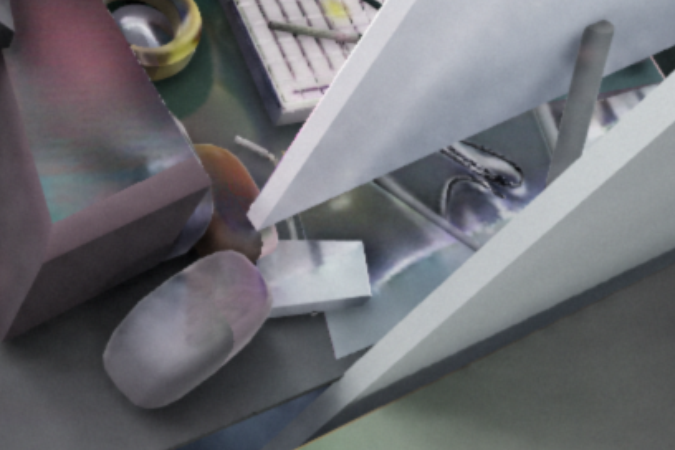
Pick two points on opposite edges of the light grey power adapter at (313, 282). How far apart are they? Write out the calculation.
Physical size ≈ 5.6 cm
Endpoints: (308, 239), (317, 310)
Size in pixels = √((317 - 308)² + (310 - 239)²) = 72 px
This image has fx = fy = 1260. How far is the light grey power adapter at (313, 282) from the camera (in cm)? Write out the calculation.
Depth = focal length · physical size / size in pixels = 1260 · 5.6 / 72 = 98.0 cm
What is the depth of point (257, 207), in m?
0.910
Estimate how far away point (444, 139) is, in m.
1.020
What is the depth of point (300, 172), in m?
0.862
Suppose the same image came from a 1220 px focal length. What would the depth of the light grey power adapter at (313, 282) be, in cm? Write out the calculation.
Depth = focal length · physical size / size in pixels = 1220 · 5.6 / 72 = 94.9 cm
